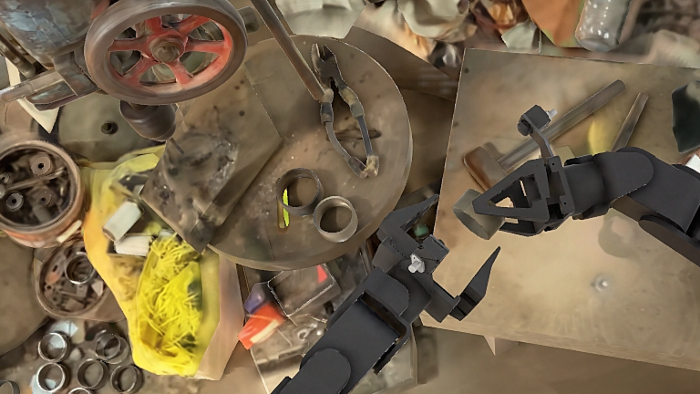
Please report the distance between the lens and the dark ring located at 283,183.
113.9 centimetres

What's the spatial distance between the flat grey-brown slab located at 209,140 and the red handwheel located at 156,36?
43.7 centimetres

Say the depth of the pliers located at 324,68.
119.9 centimetres

Please verify whether the lens is less than 62 centimetres from the clear water bottle located at 591,29.
No

what's the gap in depth from the grey ring located at 461,208 to the flat grey-brown slab located at 209,140
22.3 centimetres

Distance from camera: which is greater, pixel 499,269 or the red handwheel located at 156,36?
Pixel 499,269

